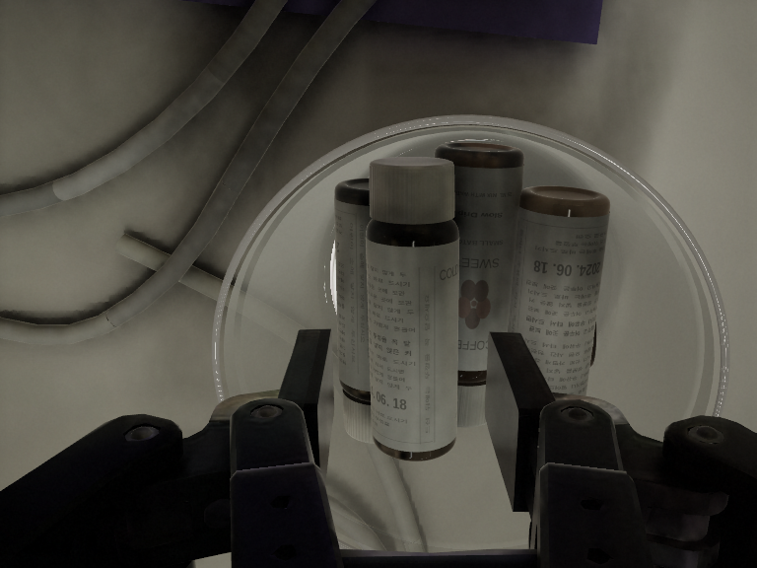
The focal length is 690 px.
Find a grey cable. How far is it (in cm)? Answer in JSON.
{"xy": [248, 153], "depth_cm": 20.8}
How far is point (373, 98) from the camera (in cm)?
21.7
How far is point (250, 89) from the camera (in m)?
0.223
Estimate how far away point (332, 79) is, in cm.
21.8
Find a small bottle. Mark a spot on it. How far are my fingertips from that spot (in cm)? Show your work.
Where the fingertips would meet: at (407, 369), depth ~ 15.8 cm
Small bottle: at (430, 285), depth ~ 16.4 cm
Forward = object depth - fingertip depth = 16.4 - 15.8 = 0.6 cm
Right of the fingertips ~ 0.6 cm
Down from the fingertips ~ -1.9 cm
Distance = sqrt(forward**2 + right**2 + down**2) = sqrt(0.6**2 + 0.6**2 + (-1.9)**2) = 2.1 cm
